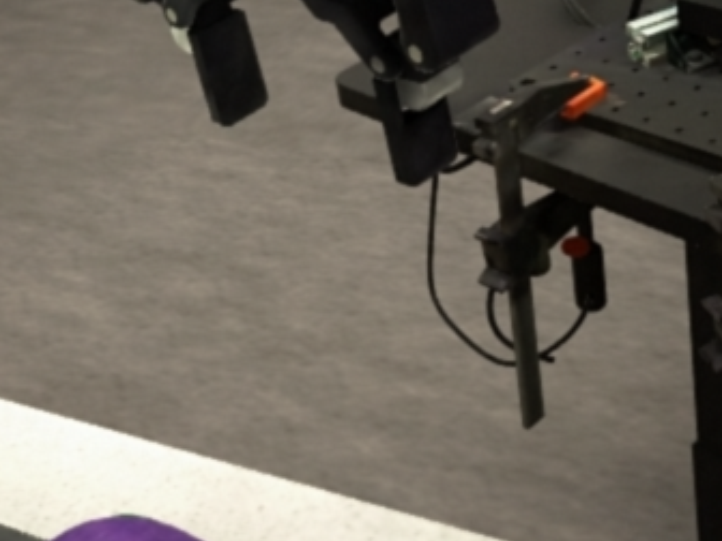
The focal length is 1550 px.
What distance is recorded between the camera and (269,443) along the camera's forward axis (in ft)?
6.772

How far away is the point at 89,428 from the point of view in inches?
26.60

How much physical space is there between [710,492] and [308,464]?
0.919 metres

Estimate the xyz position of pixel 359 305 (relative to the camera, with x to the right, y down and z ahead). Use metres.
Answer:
(-0.002, 0.051, 2.300)

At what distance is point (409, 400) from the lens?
2.097m

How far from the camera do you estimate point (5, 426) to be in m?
0.686

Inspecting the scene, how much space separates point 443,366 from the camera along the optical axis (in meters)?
2.149

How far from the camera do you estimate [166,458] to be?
2.136 feet

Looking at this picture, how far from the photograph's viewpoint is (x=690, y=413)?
1.995m

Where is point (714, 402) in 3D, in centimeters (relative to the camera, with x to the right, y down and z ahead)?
(24.6, 9.1, 111.2)

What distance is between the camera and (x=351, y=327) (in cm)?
225.8

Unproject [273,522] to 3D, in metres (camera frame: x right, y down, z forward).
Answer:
(-0.034, 0.097, 0.609)

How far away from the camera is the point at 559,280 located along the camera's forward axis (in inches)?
89.80
